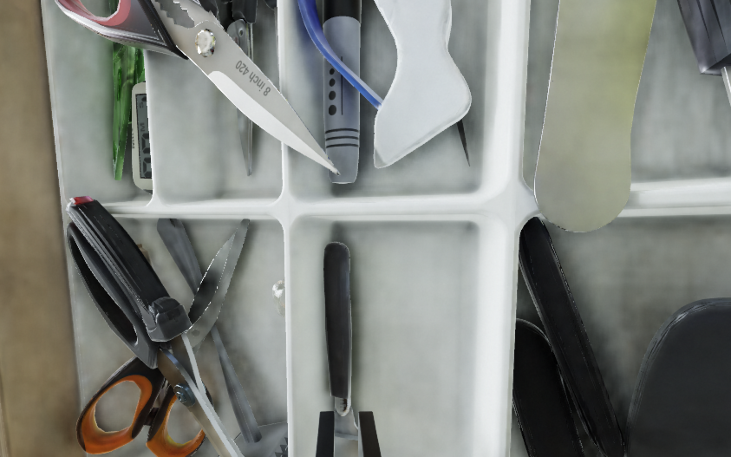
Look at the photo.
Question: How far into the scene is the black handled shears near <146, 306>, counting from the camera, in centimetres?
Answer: 14.9

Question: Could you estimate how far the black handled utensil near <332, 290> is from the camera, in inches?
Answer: 6.6

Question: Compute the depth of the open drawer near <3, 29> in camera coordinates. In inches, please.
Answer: 6.4

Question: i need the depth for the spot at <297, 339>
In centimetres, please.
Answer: 14.6

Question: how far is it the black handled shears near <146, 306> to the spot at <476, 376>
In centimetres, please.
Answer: 18.6

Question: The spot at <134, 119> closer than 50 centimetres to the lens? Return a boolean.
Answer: True

